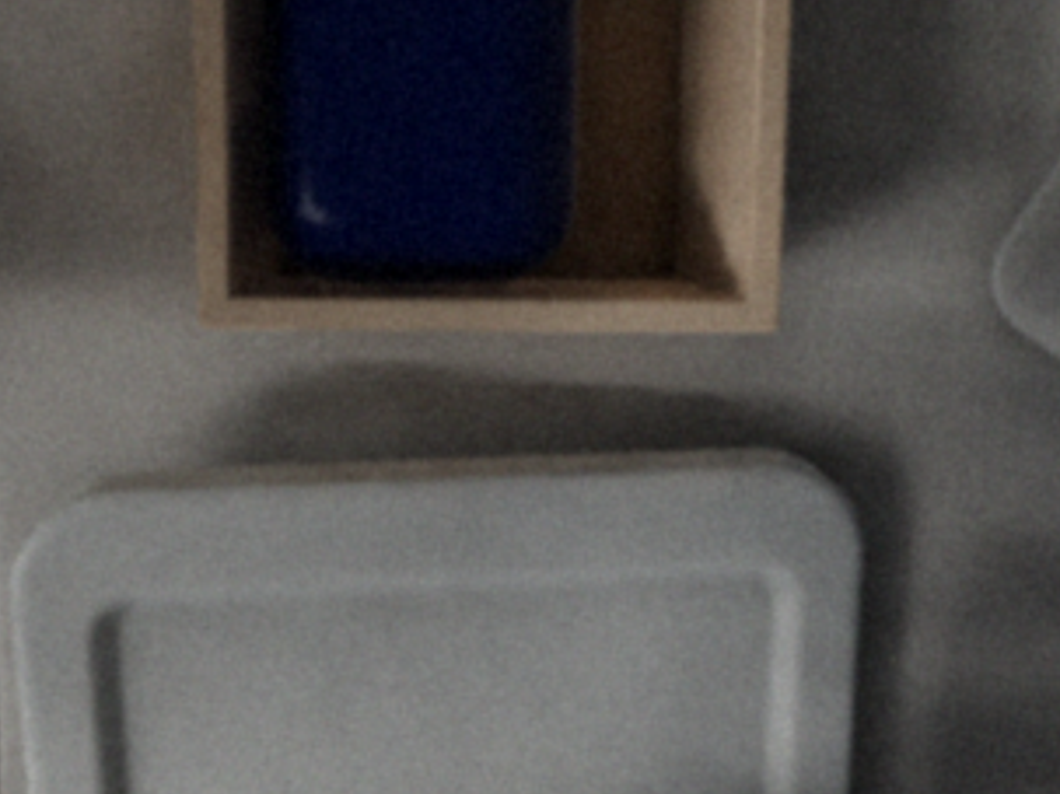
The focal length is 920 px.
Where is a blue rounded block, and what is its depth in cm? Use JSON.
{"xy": [442, 103], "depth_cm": 18.6}
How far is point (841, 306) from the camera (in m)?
0.249
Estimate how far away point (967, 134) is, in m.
0.245
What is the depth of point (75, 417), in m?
0.249
